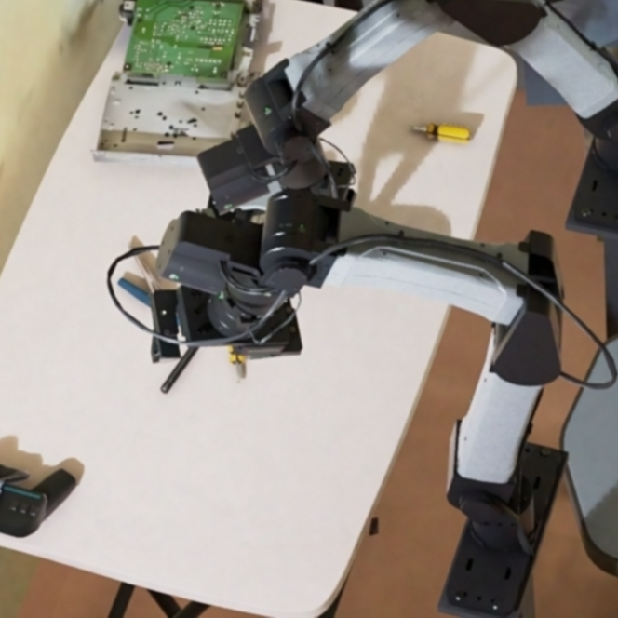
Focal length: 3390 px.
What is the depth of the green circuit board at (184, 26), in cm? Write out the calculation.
Actual size ≈ 12.3 cm
Endpoints: (134, 17), (236, 37)
Apparent size = sqrt((236 - 134)^2 + (37 - 17)^2) = 104 px
Distance = focal length * actual size / apparent size = 3390 * 12.3 / 104 = 400.9 cm
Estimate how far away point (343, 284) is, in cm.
309.2
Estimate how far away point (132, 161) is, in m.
3.77
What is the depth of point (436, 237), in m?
3.09
